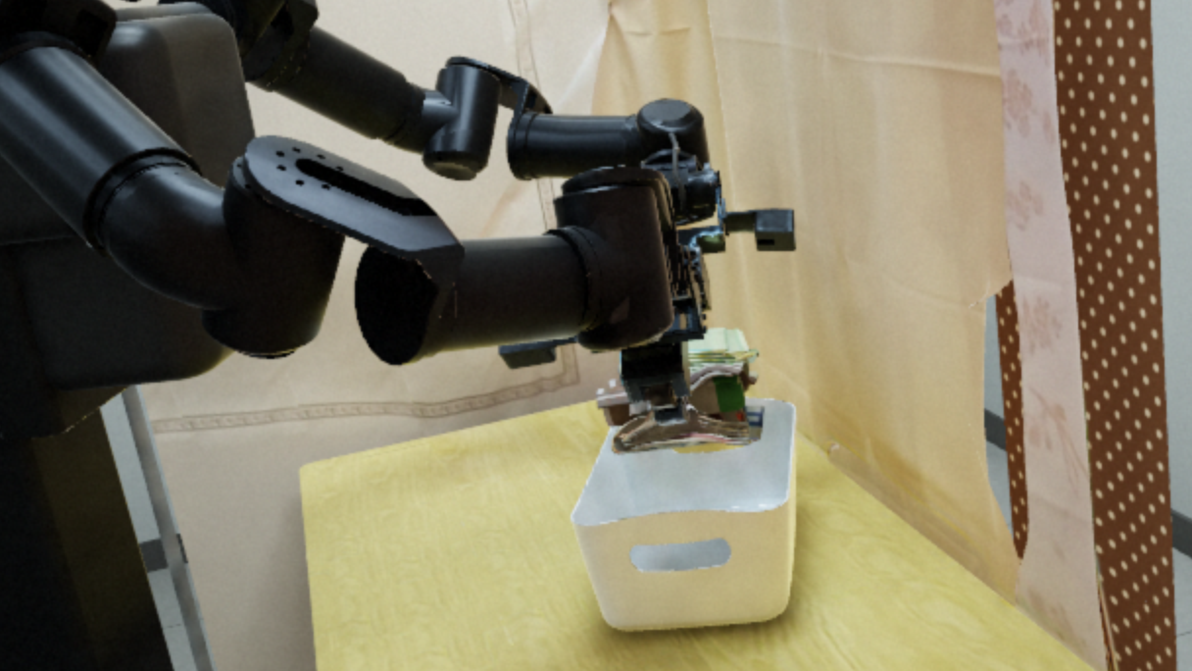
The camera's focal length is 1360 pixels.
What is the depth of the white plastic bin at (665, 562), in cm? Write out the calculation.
Physical size ≈ 20.8 cm
Edge pixels: (572, 513), (795, 513)
Size in pixels = 795 − 572 = 223 px
Distance from the camera = focal length × physical size ÷ size in pixels = 1360 × 20.8 ÷ 223 = 126.9 cm
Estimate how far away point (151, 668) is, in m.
1.401
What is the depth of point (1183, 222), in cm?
260.5
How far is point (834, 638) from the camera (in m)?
1.191
